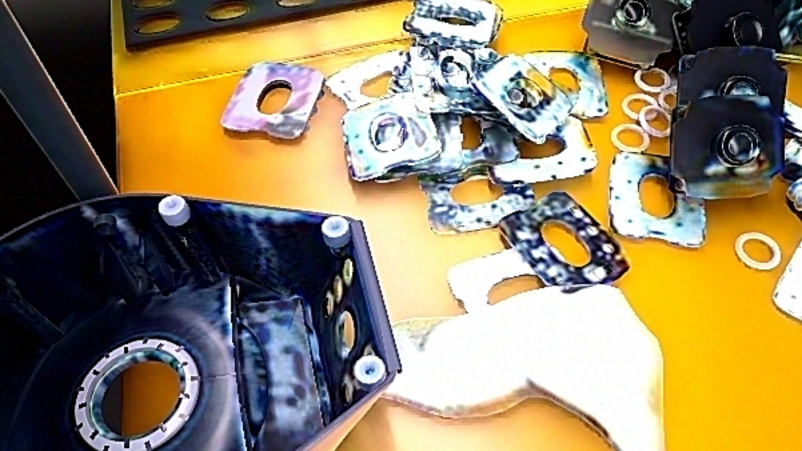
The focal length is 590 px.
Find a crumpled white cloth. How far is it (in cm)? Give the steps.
Position in the image: (527, 343)
Endpoints: (401, 320), (663, 387)
Span in pixels = √((663 − 401)² + (387 − 320)²) = 270 px
True span ≈ 10.2 cm
Distance = focal length × true span / span in pixels = 590 × 10.2 / 270 = 22.3 cm
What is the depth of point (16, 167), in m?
1.252
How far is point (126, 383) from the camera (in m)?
0.227
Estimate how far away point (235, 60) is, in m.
0.324
